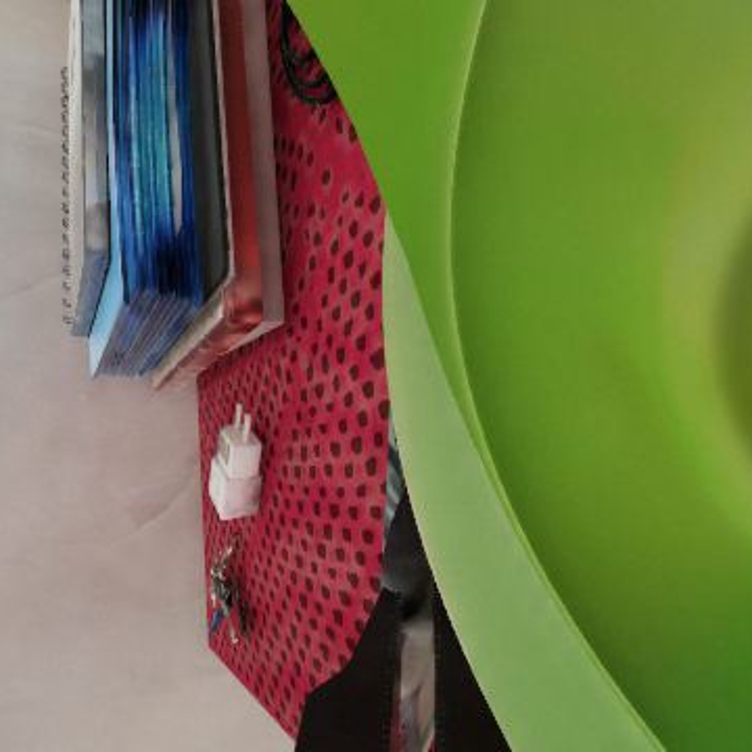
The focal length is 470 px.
(1) How far forward along the tool axis does the white charger plug at pixel (245, 487) sit relative to the gripper's fingertips?
Solution: Approx. 157mm.
(2) How far forward along the tool axis does the grey spiral notebook at pixel (92, 274) sit relative to the gripper's fingertips?
Solution: Approx. 174mm.
(3) How far forward along the tool axis does the blue folder at pixel (118, 216) sit relative to the gripper's fingertips?
Solution: Approx. 155mm.
(4) Vertical offset of the grey spiral notebook at pixel (92, 274) w.r.t. gripper axis, gripper frame.
Solution: 28mm up.
(5) Give me the in-plane correction for aiming the gripper at the blue folder at pixel (118, 216).
Solution: 146mm to the left / 60mm up.
(6) What's the lateral misalignment of the grey spiral notebook at pixel (92, 274) relative to the jaws?
Solution: 180mm to the left.
